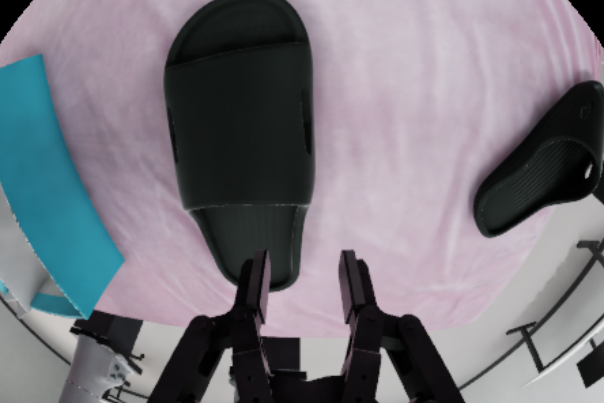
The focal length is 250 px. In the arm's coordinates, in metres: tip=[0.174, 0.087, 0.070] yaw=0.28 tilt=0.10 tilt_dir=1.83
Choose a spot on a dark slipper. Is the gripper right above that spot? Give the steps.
Dark slipper: pixel (229, 71)
Spot straight below the gripper: (303, 210)
Error right in the image ~ -0.043 m
Error up in the image ~ 0.103 m
Image right, in the arm's axes = (cos(yaw), sin(yaw)) = (cos(0.28), sin(0.28)) = (0.961, 0.276)
Image up, in the arm's axes = (-sin(yaw), cos(yaw)) = (-0.276, 0.961)
Move = error right * image right + error up * image up = -0.043 * (0.961, 0.276) + 0.103 * (-0.276, 0.961) = (-0.070, 0.087) m
Goal = tip + move = (0.174, 0.087) + (-0.070, 0.087) = (0.104, 0.174) m
Length of the move = sqrt((-0.070)**2 + 0.087**2) = 0.112 m
Lined up (within 0.02 m)? 0.112 >= 0.02, so no
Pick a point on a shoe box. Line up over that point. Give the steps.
Shoe box: pixel (36, 180)
Spot straight below the gripper: (303, 210)
Error right in the image ~ -0.250 m
Error up in the image ~ 0.060 m
Image right, in the arm's axes = (cos(yaw), sin(yaw)) = (cos(0.28), sin(0.28)) = (0.961, 0.276)
Image up, in the arm's axes = (-sin(yaw), cos(yaw)) = (-0.276, 0.961)
Move = error right * image right + error up * image up = -0.250 * (0.961, 0.276) + 0.060 * (-0.276, 0.961) = (-0.257, -0.011) m
Goal = tip + move = (0.174, 0.087) + (-0.257, -0.011) = (-0.083, 0.076) m
Length of the move = sqrt((-0.257)**2 + (-0.011)**2) = 0.257 m
Lined up before moving (within 0.02 m)? 0.257 >= 0.02, so no
